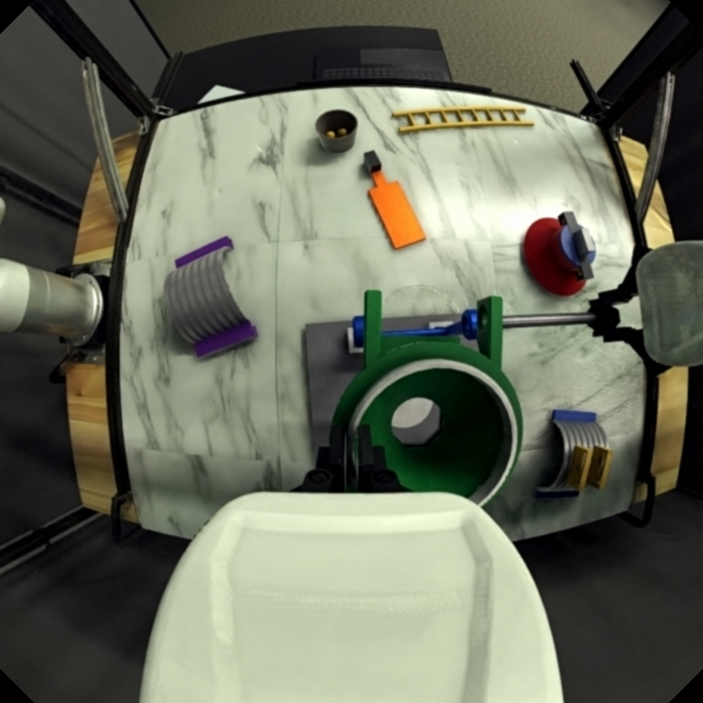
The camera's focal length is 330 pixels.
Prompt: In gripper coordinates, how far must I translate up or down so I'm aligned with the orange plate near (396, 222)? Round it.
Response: up by 0.15 m

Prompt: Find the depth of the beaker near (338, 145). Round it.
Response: 0.41 m

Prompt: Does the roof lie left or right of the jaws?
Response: right

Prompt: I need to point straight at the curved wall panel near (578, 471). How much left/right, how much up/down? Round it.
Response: right by 0.30 m, then down by 0.15 m

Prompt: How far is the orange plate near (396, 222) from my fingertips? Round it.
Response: 0.34 m

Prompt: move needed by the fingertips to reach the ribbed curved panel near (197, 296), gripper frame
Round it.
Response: left by 0.19 m, then up by 0.07 m, then forward by 0.21 m

